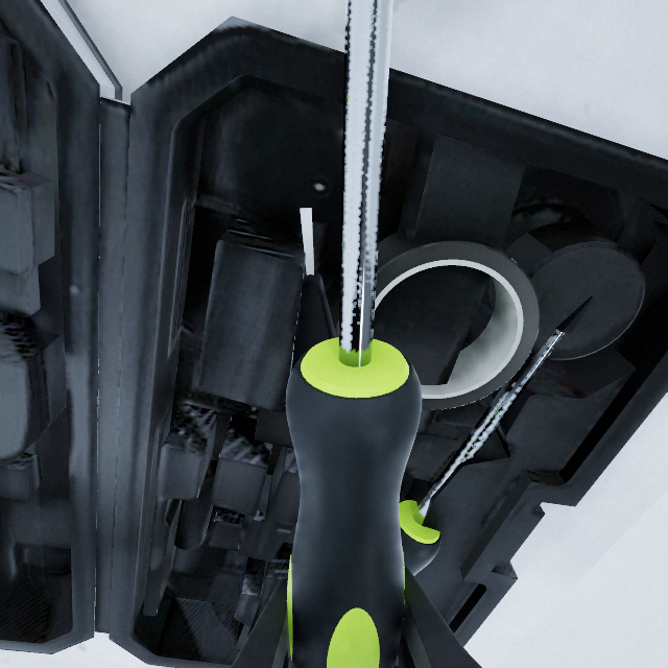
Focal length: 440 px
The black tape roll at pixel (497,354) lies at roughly 124 millimeters from the camera.
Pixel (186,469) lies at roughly 146 millimeters from the camera.
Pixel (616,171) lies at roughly 95 millimeters from the camera.
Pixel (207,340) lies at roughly 121 millimeters from the camera.
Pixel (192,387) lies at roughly 157 millimeters from the camera.
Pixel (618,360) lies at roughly 133 millimeters from the camera.
